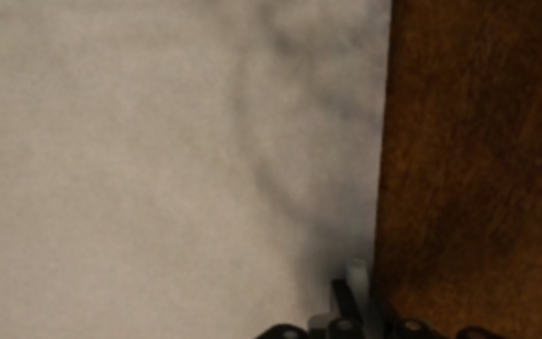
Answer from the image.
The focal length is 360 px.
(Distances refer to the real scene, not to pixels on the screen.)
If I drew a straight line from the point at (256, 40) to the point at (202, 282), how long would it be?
10.7 centimeters.

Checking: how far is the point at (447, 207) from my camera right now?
15.7 centimeters.

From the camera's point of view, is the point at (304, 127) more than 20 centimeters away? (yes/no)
No.

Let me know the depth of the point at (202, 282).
16.3 centimeters.

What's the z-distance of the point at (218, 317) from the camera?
16.5 centimeters.

